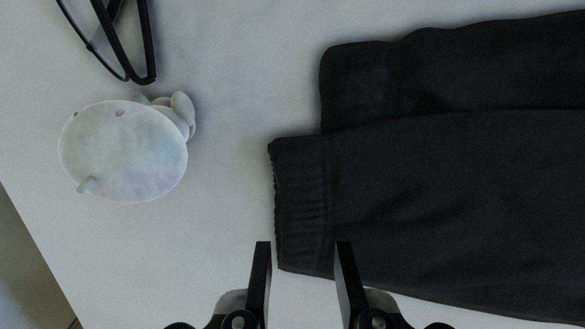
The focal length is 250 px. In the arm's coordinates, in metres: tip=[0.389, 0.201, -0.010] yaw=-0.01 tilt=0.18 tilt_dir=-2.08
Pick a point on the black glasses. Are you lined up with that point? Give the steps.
Black glasses: at (86, 20)
Spot straight below the gripper: (305, 205)
Gap right in the image ≈ -0.101 m
Gap up in the image ≈ 0.105 m
Image right, in the arm's axes = (cos(yaw), sin(yaw)) = (cos(-0.01), sin(-0.01)) = (1.000, -0.010)
Image up, in the arm's axes = (-sin(yaw), cos(yaw)) = (0.010, 1.000)
Move = gap right * image right + gap up * image up = -0.101 * (1.000, -0.010) + 0.105 * (0.010, 1.000) = (-0.100, 0.106) m
New position = tip + move = (0.389, 0.201) + (-0.100, 0.106) = (0.289, 0.307) m
Distance to move = sqrt((-0.100)^2 + 0.106^2) = 0.146 m
Lined up (within 0.02 m)? 0.146 >= 0.02, so no
